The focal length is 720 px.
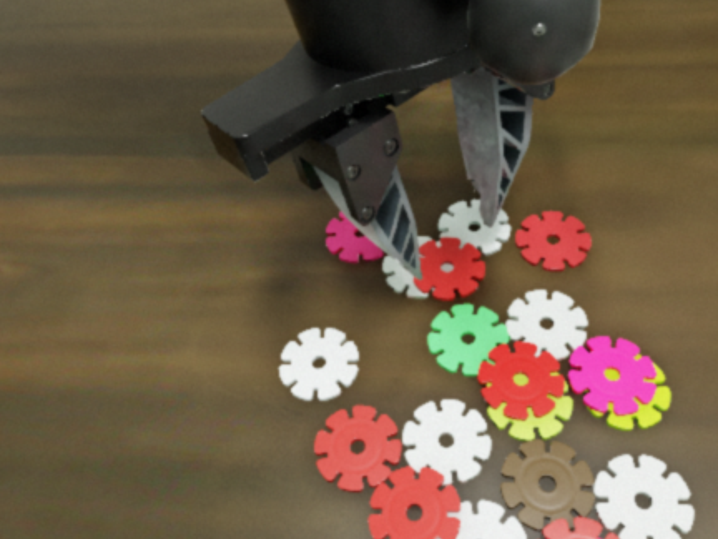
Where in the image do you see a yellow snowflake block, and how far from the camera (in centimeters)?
[645,418], 26.2 centimeters

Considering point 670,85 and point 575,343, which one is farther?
point 670,85

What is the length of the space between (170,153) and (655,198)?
0.241m

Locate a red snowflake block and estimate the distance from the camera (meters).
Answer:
(447, 283), 0.303 meters

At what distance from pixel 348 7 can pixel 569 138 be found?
7.51 inches

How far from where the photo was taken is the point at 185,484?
27.0cm

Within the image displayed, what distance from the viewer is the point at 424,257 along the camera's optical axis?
0.312 m

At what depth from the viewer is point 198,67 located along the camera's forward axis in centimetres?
41.7

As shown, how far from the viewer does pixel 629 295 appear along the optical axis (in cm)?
29.5

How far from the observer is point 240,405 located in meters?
0.287

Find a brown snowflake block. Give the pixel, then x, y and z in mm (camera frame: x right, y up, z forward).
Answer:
(527, 481), at (59, -74, 254)

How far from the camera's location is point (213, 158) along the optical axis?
370mm

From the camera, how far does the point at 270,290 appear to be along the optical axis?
31.7cm

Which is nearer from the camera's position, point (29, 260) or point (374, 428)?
point (374, 428)

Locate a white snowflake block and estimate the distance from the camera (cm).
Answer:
(552,306), 29.3 cm

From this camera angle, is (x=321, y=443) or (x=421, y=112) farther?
(x=421, y=112)

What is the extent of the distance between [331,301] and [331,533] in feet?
0.312

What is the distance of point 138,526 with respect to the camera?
26.3cm

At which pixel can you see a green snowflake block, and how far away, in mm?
(451, 331), 292 mm

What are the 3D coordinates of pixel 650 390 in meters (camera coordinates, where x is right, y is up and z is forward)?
(0.107, -0.044, 0.265)

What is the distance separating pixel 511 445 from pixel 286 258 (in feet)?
0.419

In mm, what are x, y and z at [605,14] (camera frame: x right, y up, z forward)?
(142, 147, 405)
